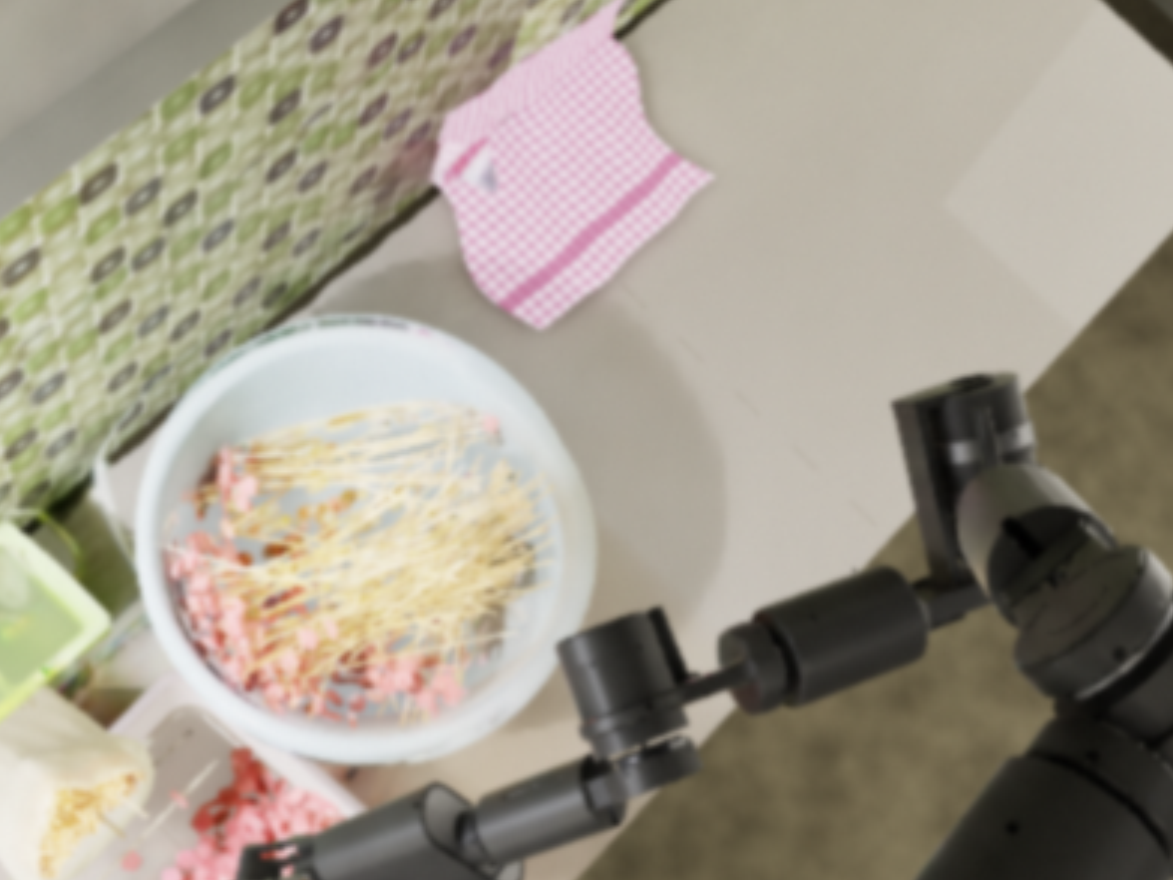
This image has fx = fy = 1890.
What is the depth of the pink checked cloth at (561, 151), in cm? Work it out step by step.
Physical size ≈ 19.6 cm
Edges: (506, 73), (632, 250)
Size in pixels = √((632 − 506)² + (250 − 73)²) = 217 px
Distance = focal length × physical size / size in pixels = 1890 × 19.6 / 217 = 170.7 cm
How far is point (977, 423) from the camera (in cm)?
116.6
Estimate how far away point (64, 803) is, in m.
1.264
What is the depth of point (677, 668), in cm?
113.2
